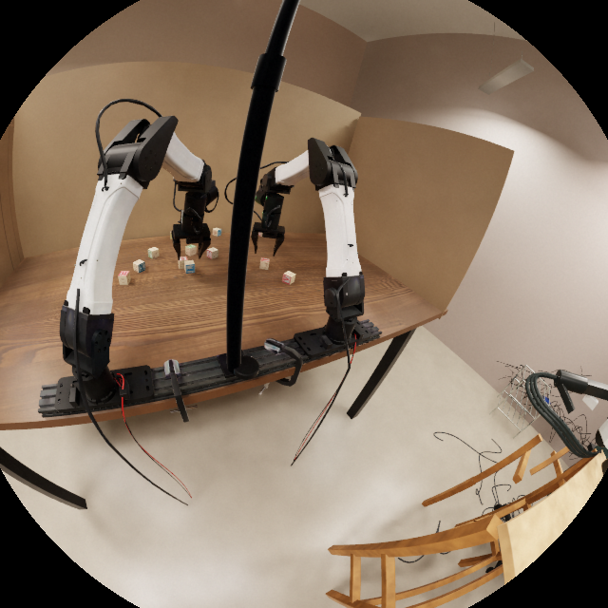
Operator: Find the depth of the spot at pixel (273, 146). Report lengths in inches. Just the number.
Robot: 35.7
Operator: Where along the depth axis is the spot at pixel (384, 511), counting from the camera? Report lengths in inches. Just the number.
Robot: 29.8
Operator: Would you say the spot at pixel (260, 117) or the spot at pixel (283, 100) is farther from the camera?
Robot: spot at pixel (283, 100)
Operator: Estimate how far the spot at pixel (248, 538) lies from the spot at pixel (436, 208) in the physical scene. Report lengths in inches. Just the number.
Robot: 60.1
